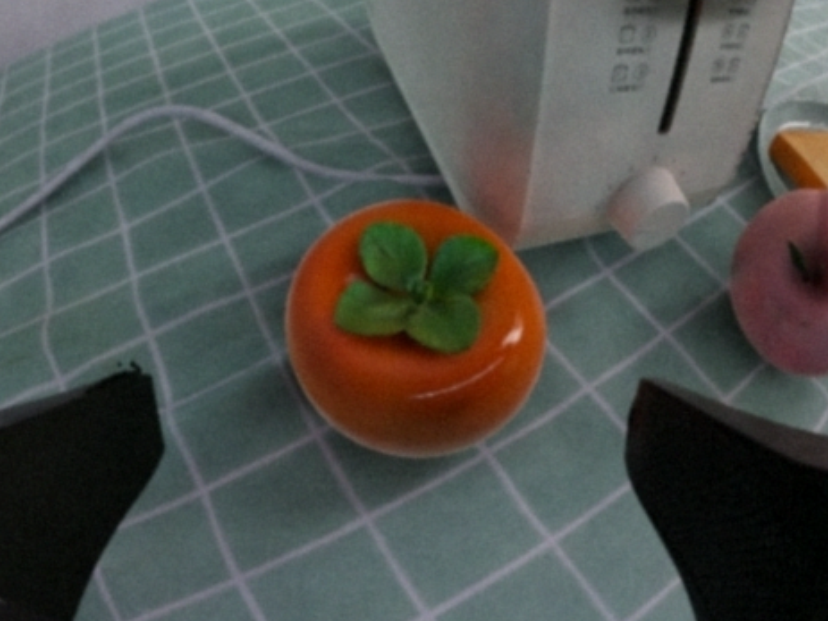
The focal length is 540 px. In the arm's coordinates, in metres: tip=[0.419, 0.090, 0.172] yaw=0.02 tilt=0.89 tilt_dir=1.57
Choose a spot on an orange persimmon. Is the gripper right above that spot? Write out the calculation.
Orange persimmon: at (405, 360)
Spot straight below the gripper: (400, 508)
Error right in the image ≈ 0.003 m
Error up in the image ≈ 0.028 m
Image right, in the arm's axes = (cos(yaw), sin(yaw)) = (cos(0.02), sin(0.02)) = (1.000, 0.020)
Image up, in the arm's axes = (-sin(yaw), cos(yaw)) = (-0.020, 1.000)
Move = error right × image right + error up × image up = 0.003 × (1.000, 0.020) + 0.028 × (-0.020, 1.000) = (0.002, 0.028) m
Target = tip + move = (0.419, 0.090) + (0.002, 0.028) = (0.421, 0.118) m
Length of the move = √(0.002² + 0.028²) = 0.028 m
Lined up (within 0.02 m)? 0.028 ≥ 0.02, so no
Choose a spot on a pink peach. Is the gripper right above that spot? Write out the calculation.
Pink peach: at (798, 262)
Spot straight below the gripper: (400, 508)
Error right in the image ≈ 0.142 m
Error up in the image ≈ 0.063 m
Image right, in the arm's axes = (cos(yaw), sin(yaw)) = (cos(0.02), sin(0.02)) = (1.000, 0.020)
Image up, in the arm's axes = (-sin(yaw), cos(yaw)) = (-0.020, 1.000)
Move = error right × image right + error up × image up = 0.142 × (1.000, 0.020) + 0.063 × (-0.020, 1.000) = (0.141, 0.066) m
Target = tip + move = (0.419, 0.090) + (0.141, 0.066) = (0.560, 0.156) m
Length of the move = √(0.141² + 0.066²) = 0.156 m
Lined up (within 0.02 m)? 0.156 ≥ 0.02, so no
